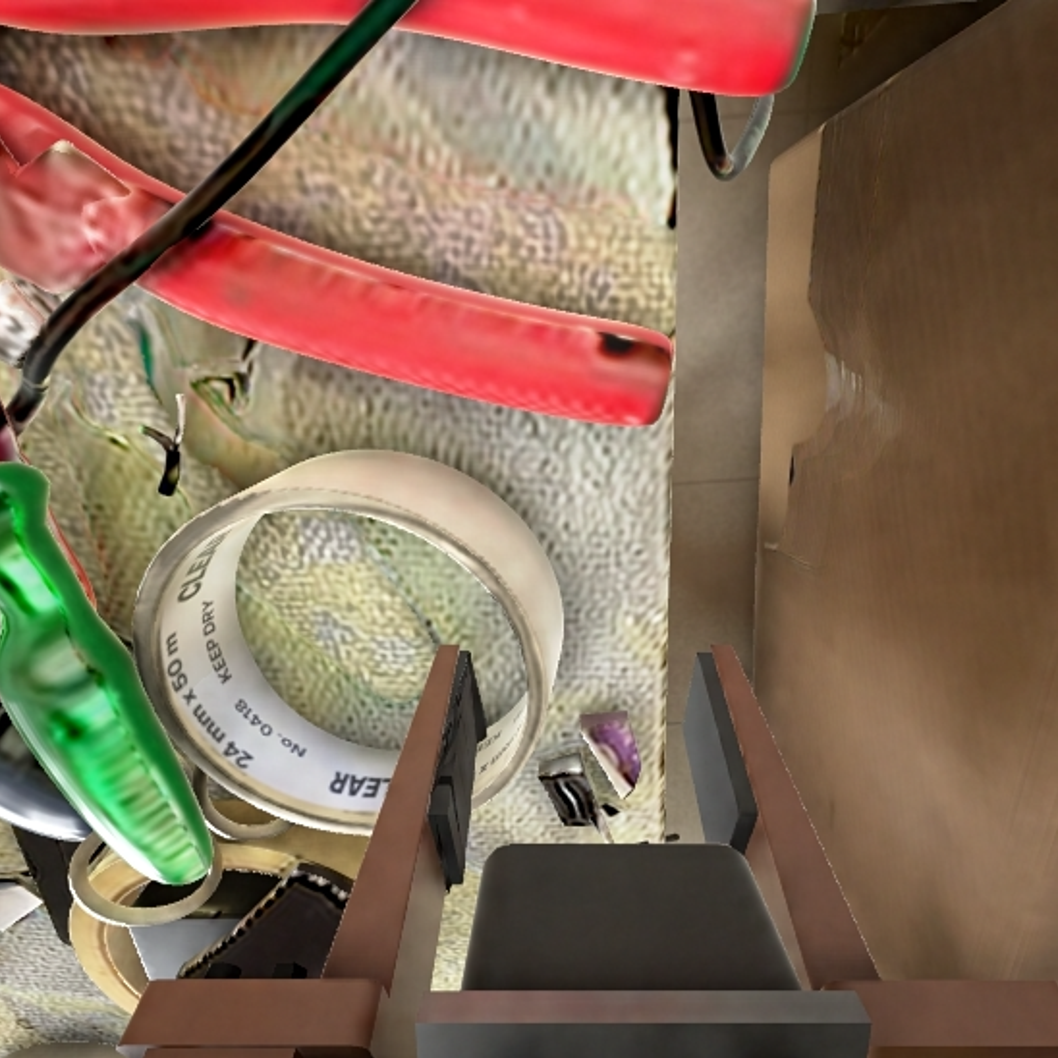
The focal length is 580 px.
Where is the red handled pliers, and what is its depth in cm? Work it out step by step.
Location: (333, 313)
Edge pixels: (162, 254), (667, 395)
Apparent size = sqrt((667 - 162)**2 + (395 - 254)**2) = 524 px
Physical size ~ 8.5 cm
Distance = focal length * physical size / apparent size = 580 * 8.5 / 524 = 9.4 cm
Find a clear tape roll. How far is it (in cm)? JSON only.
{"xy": [213, 682], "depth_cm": 14.2}
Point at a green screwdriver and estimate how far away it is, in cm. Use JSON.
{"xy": [2, 512], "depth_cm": 10.3}
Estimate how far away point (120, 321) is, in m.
0.120
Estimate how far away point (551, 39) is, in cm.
8.6
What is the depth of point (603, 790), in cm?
17.2
